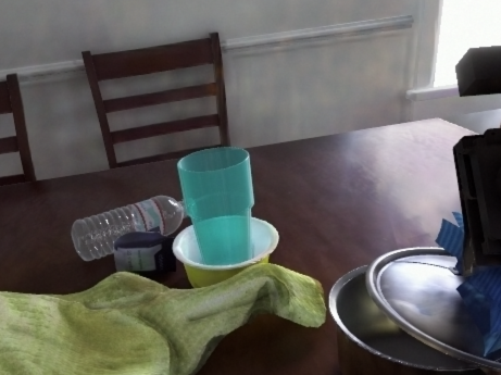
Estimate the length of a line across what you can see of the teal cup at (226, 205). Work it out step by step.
Physical size ≈ 8.3 cm
Edge pixels: (185, 210), (254, 202)
Size in pixels = sqrt((254 - 185)^2 + (210 - 202)^2) = 69 px
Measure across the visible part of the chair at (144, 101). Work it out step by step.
Physical size ≈ 39.9 cm
Edge pixels: (96, 109), (224, 90)
Size in pixels = sqrt((224 - 96)^2 + (109 - 90)^2) = 129 px
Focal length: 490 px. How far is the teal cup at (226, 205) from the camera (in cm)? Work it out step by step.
Depth = focal length * physical size / size in pixels = 490 * 8.3 / 69 = 58.9 cm
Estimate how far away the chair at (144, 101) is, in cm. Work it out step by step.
Depth = focal length * physical size / size in pixels = 490 * 39.9 / 129 = 151.6 cm
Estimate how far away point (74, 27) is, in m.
1.48
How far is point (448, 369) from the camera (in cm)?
36.7
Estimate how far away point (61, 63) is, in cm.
151.1
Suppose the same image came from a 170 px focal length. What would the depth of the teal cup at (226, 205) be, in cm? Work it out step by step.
Depth = focal length * physical size / size in pixels = 170 * 8.3 / 69 = 20.4 cm
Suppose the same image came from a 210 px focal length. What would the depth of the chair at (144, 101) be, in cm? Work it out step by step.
Depth = focal length * physical size / size in pixels = 210 * 39.9 / 129 = 65.0 cm
